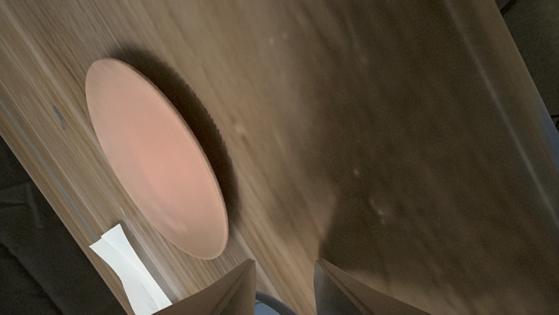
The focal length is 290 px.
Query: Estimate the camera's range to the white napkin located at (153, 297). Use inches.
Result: 12.7 inches
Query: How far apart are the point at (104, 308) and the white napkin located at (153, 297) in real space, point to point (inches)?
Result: 15.3 inches
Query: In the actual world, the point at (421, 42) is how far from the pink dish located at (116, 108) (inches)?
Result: 5.4 inches
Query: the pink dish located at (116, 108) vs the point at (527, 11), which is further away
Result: the point at (527, 11)
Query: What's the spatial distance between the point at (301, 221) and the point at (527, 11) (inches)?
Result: 34.2 inches
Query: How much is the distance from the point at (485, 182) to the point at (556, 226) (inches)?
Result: 0.5 inches
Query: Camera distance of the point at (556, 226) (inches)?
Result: 2.1 inches
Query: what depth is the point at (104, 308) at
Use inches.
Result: 23.6 inches
